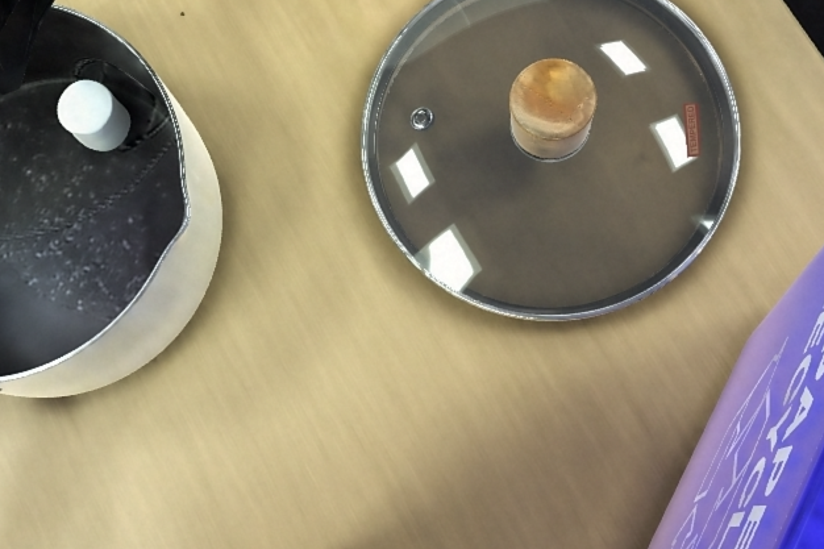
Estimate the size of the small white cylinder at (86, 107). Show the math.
True size ~ 3.6 cm
Edge pixels: (67, 88), (121, 143)
Size in the image = sqrt((121 - 67)**2 + (143 - 88)**2) = 77 px
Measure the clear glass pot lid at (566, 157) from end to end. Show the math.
True size ~ 17.0 cm
Edge pixels: (419, 10), (681, 272)
Size in the image = sqrt((681 - 419)**2 + (272 - 10)**2) = 371 px
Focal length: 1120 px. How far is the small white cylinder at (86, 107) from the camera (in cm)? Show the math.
Distance from the camera = focal length * true size / size in the image = 1120 * 3.6 / 77 = 52.4 cm
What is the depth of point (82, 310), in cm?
52.1
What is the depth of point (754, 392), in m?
0.356
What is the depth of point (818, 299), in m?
0.315
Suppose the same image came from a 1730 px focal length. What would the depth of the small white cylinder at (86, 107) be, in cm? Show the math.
Distance from the camera = focal length * true size / size in the image = 1730 * 3.6 / 77 = 80.9 cm
